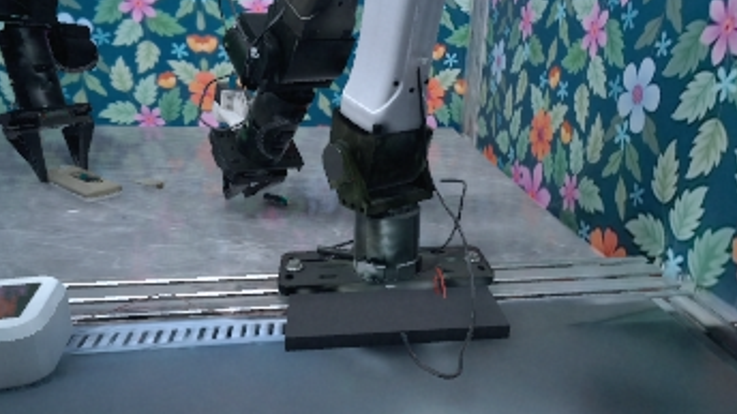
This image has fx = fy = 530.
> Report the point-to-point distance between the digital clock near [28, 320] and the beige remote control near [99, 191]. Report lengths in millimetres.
396 millimetres.
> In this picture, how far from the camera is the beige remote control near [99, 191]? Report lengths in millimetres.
733 millimetres.
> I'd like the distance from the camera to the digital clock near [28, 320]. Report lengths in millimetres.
371 millimetres.
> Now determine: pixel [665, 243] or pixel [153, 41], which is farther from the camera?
Pixel [153, 41].
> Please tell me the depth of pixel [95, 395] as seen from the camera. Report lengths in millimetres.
371 millimetres.
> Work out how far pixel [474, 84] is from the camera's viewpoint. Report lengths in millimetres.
1224 millimetres.
